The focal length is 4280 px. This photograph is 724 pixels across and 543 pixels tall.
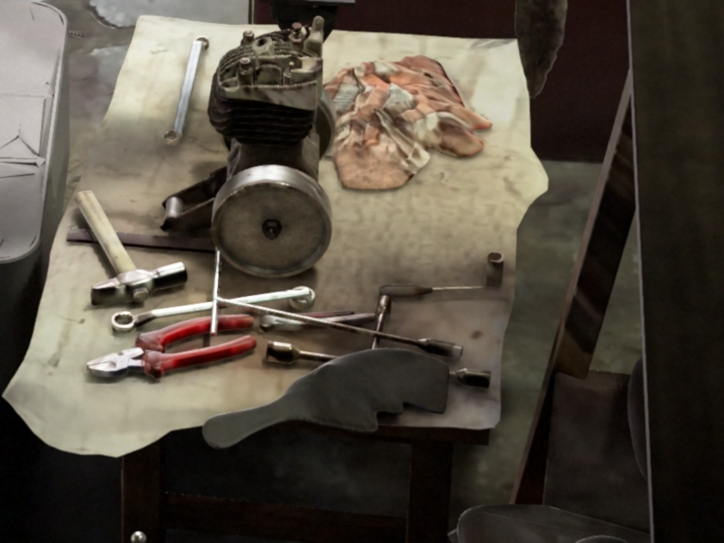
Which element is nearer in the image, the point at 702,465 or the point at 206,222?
the point at 702,465

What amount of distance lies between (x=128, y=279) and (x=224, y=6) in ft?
3.467

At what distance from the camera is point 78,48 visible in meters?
5.397

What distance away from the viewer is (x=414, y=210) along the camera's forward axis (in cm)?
463.7

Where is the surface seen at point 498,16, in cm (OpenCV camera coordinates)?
(16.3, -30.5, 512.4)

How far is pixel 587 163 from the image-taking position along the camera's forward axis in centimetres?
524.5

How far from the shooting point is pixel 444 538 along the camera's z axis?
4.536 m

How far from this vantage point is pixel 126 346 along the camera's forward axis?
14.561 ft

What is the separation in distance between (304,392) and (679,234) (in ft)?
3.715

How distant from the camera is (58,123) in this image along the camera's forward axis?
4.888 m

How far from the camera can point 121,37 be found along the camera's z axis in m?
5.420

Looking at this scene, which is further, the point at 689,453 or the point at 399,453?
the point at 399,453

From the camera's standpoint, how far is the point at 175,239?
180.08 inches

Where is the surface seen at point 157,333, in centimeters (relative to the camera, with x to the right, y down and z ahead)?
(-21.1, 6.4, 443.1)

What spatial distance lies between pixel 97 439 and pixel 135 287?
0.665 ft

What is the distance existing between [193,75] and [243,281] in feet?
1.153

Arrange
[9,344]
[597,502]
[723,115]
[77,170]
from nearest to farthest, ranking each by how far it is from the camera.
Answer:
1. [723,115]
2. [597,502]
3. [9,344]
4. [77,170]
